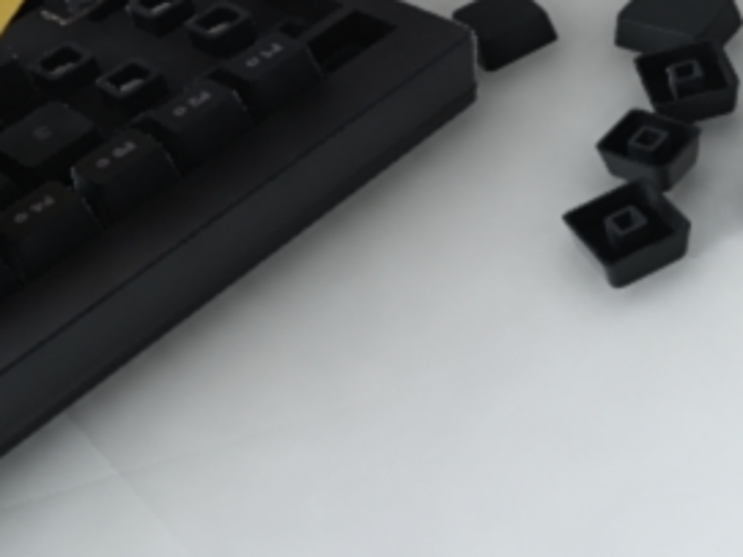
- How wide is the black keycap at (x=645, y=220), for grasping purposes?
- 1.8 cm
